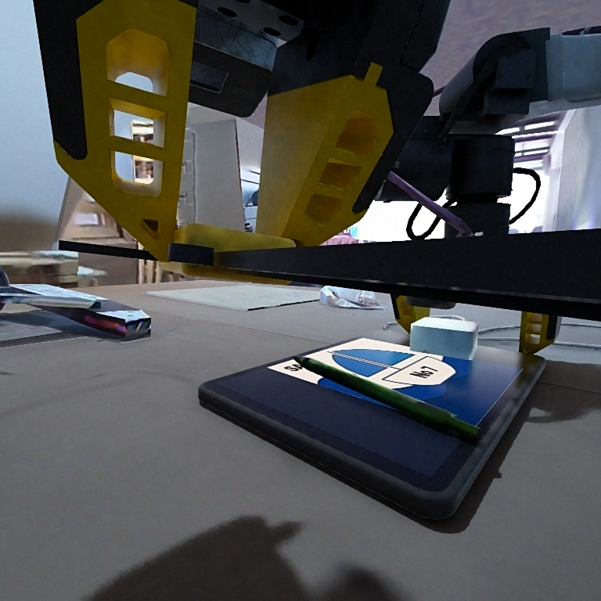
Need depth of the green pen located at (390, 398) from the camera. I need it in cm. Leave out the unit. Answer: 19.1
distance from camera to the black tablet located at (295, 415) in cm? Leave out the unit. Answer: 18.2
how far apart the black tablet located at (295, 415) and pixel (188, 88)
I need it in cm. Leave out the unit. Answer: 15.4
